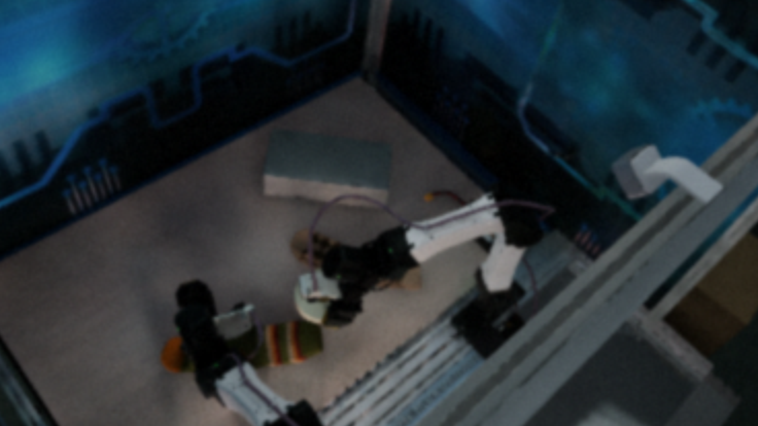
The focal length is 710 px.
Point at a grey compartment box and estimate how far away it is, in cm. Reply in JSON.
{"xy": [314, 178], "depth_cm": 171.9}
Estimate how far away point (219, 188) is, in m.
1.750
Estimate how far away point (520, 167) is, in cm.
184.7
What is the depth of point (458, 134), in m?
1.974
